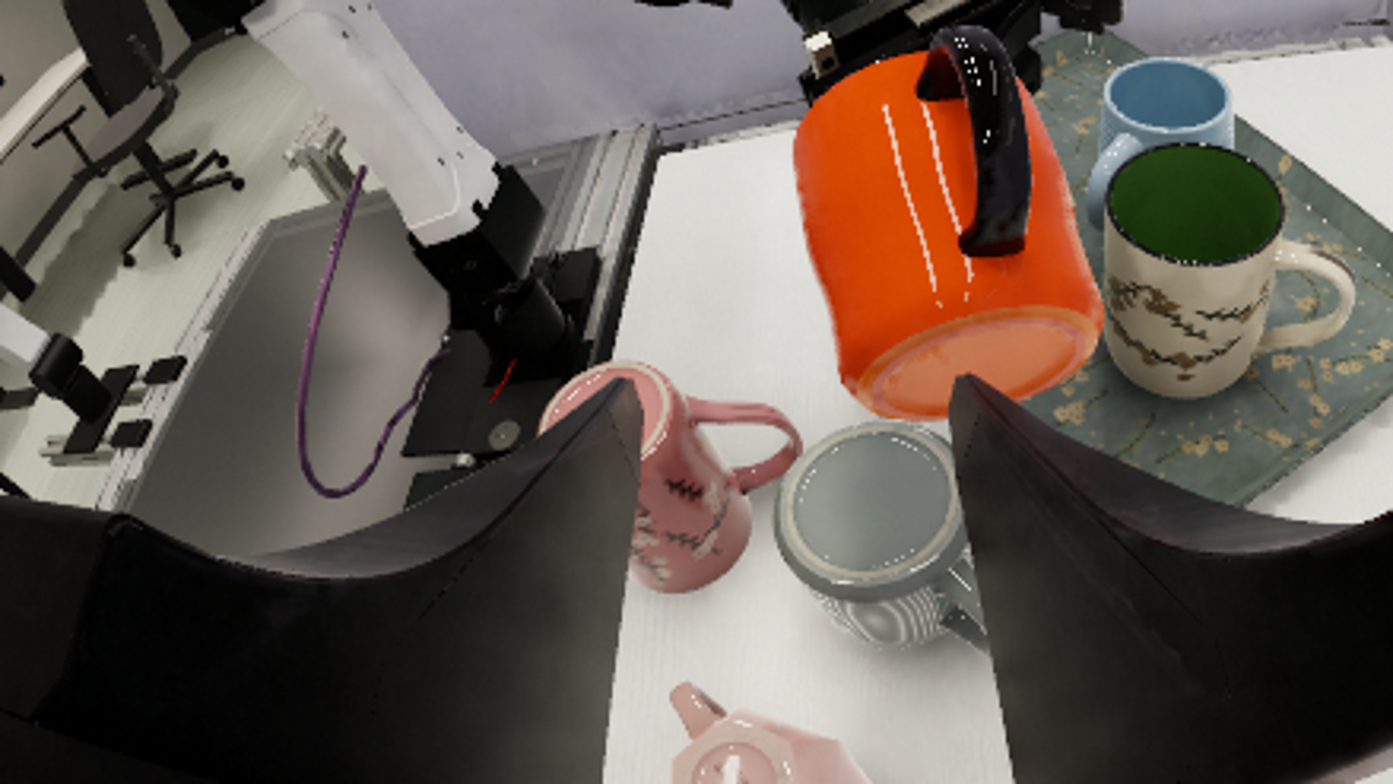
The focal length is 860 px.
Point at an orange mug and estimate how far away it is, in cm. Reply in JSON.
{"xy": [975, 261], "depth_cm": 21.8}
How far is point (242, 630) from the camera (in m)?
0.040
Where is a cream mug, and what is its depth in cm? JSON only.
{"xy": [1188, 245], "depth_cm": 51.0}
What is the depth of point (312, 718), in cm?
4.5
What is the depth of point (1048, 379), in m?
0.259
